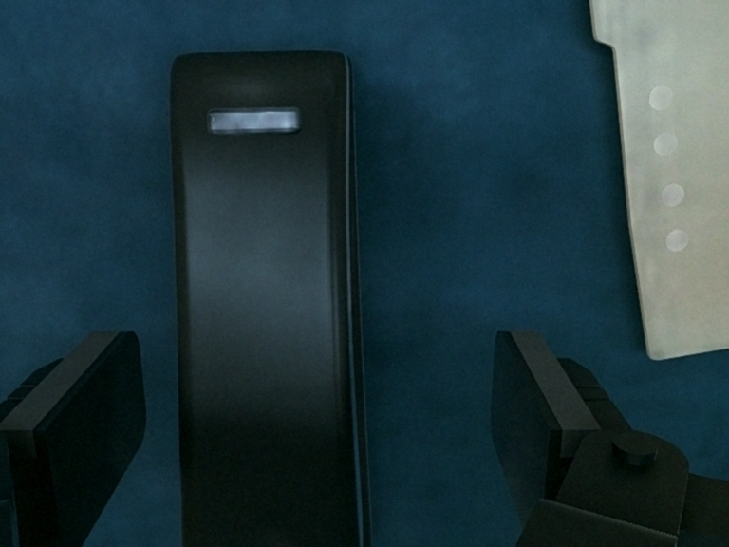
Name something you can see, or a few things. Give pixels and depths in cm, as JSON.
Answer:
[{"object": "black stapler", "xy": [252, 156], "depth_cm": 10.4}]

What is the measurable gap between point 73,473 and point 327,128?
0.199ft

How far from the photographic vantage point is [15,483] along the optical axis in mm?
86

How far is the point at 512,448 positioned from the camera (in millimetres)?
113

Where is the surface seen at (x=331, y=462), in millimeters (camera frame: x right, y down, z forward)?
(-5, 29, 108)

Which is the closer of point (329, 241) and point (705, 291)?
point (329, 241)

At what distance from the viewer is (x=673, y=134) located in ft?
0.446

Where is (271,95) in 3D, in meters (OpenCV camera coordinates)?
(-0.014, -0.026, 0.105)

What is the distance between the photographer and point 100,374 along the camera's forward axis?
109 mm

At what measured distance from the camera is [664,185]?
0.457 feet

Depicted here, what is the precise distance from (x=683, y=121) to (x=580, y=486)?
8.7 cm

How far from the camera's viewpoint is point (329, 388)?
107mm

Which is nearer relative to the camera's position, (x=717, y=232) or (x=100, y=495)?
(x=100, y=495)

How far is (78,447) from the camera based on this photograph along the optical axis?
101 millimetres

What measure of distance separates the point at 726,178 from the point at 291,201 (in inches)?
3.49

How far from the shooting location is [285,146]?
104mm

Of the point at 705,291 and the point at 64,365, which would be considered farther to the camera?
the point at 705,291
